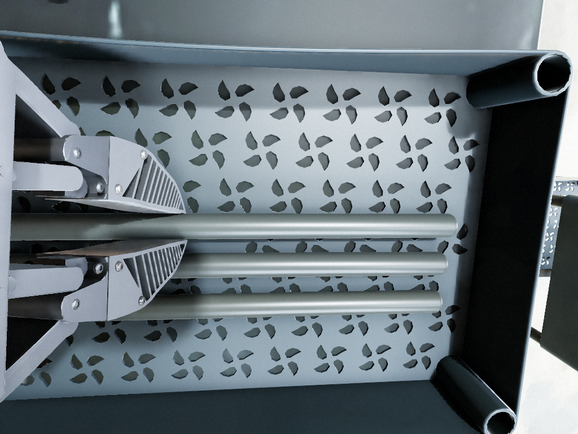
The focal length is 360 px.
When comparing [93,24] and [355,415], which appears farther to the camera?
[355,415]

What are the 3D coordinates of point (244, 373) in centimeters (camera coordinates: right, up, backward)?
(-2.7, -9.5, -21.6)

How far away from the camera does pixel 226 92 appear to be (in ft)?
0.609

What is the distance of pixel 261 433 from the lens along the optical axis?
0.586ft

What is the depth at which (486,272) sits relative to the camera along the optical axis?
0.204m

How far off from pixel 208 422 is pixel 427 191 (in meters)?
0.174

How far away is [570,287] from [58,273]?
473 mm

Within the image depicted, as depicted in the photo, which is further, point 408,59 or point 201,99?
point 201,99

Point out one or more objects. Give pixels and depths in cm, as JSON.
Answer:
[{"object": "metallic grey pole", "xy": [288, 302], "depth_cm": 19.5}, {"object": "black open tray", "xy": [475, 280], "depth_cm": 21.4}]

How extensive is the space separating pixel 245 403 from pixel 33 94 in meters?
0.181

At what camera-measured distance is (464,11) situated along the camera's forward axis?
0.190 meters

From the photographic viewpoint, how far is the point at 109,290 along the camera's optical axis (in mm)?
123

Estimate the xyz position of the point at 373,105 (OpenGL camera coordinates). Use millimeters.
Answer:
(46, 60, -192)

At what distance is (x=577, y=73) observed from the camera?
1001mm

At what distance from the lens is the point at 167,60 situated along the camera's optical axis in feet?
0.554

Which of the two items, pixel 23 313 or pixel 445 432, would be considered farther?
pixel 445 432

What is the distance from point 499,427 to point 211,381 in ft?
0.526

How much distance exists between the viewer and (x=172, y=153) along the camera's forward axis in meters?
0.187
